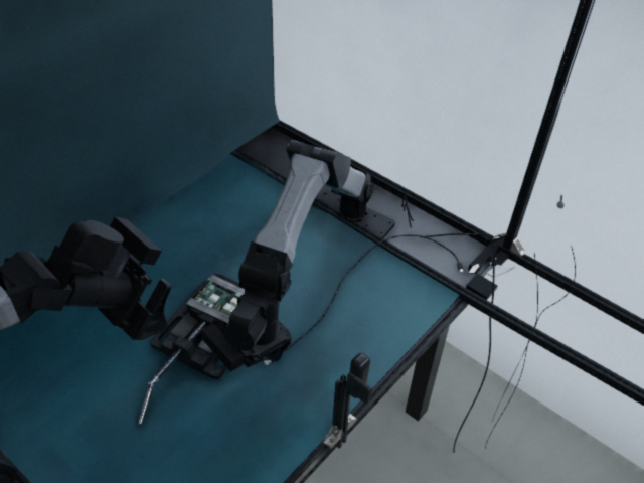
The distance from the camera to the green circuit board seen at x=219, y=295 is 1.37 metres.
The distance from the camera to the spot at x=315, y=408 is 1.26 metres.
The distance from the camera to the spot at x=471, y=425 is 2.06 metres.
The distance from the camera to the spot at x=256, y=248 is 1.13 metres.
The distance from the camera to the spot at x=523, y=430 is 2.06 metres.
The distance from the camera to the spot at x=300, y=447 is 1.20 metres.
